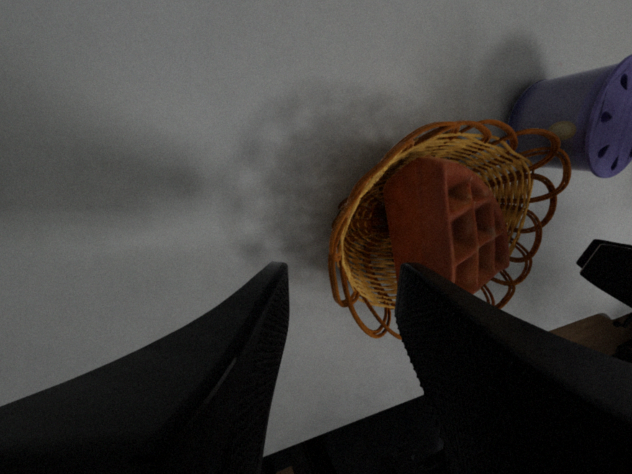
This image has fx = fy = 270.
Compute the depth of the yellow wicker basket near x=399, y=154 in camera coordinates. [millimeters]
125 mm
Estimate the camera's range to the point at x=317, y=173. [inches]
6.0 in
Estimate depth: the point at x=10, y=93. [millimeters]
97 mm
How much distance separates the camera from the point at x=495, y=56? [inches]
7.0 in
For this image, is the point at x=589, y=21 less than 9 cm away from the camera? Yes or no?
No
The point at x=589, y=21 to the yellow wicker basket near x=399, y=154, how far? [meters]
0.235 m
